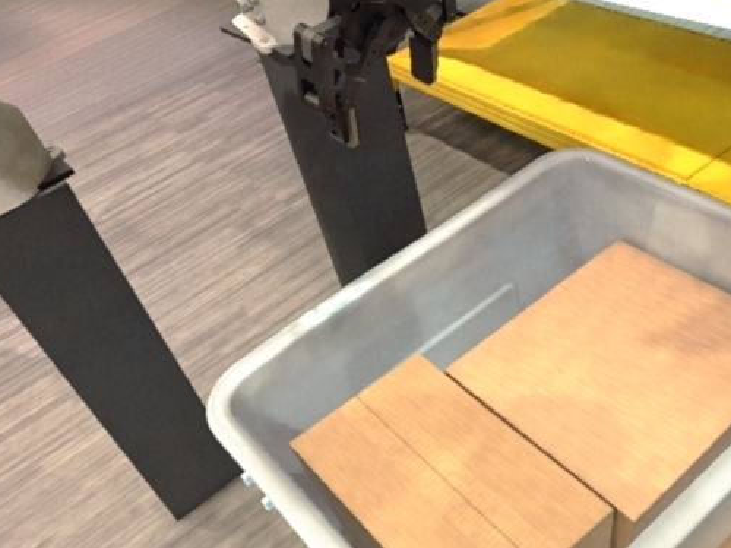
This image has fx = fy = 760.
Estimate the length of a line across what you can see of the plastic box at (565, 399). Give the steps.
Real size ≈ 47.8 cm
Opposite edges: (403, 248), (721, 543)
Size in the image = √((721 − 403)² + (543 − 248)²) = 434 px
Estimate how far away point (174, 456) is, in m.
1.25
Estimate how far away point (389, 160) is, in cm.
126.4
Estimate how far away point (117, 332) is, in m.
1.07
